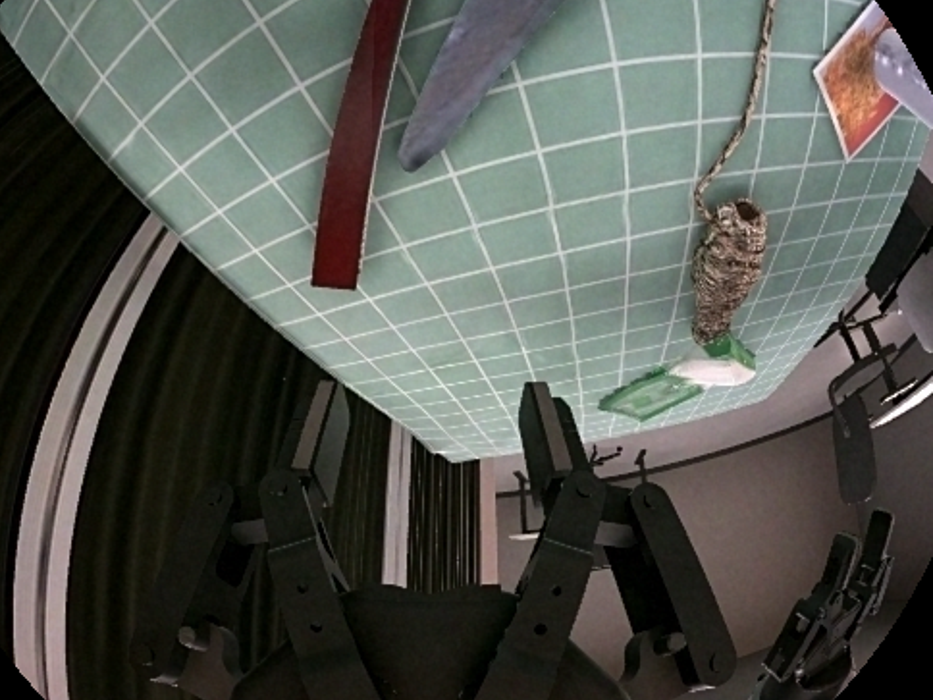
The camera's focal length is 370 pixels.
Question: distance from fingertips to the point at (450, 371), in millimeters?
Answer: 236 mm.

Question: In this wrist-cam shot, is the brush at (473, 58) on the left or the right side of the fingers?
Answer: Right.

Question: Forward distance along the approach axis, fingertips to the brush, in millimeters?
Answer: 77 mm.

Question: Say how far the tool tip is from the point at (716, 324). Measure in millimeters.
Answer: 259 mm.

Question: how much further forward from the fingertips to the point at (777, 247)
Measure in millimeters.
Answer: 117 mm.

